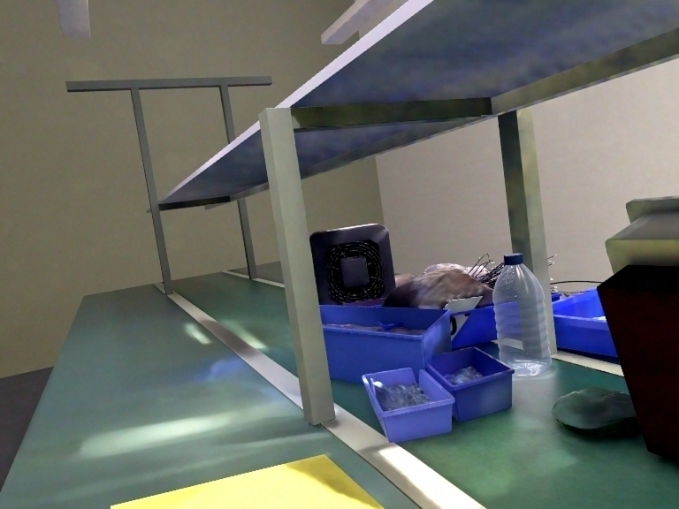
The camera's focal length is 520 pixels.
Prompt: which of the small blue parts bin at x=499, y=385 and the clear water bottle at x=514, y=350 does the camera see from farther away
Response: the clear water bottle

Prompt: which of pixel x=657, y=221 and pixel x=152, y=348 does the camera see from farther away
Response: pixel x=152, y=348

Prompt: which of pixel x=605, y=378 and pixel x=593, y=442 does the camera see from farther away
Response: pixel x=605, y=378

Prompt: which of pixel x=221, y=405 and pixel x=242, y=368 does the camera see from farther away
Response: pixel x=242, y=368

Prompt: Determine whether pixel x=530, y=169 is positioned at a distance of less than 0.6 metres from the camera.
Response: no

